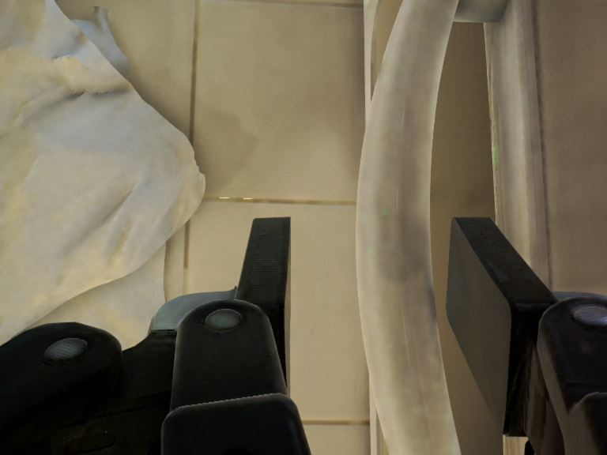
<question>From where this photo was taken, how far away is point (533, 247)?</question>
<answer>13.8 cm</answer>
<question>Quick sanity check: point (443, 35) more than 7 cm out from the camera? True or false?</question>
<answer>True</answer>
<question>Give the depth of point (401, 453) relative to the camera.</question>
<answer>13.0 cm</answer>
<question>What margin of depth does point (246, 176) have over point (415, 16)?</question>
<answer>19.9 cm</answer>
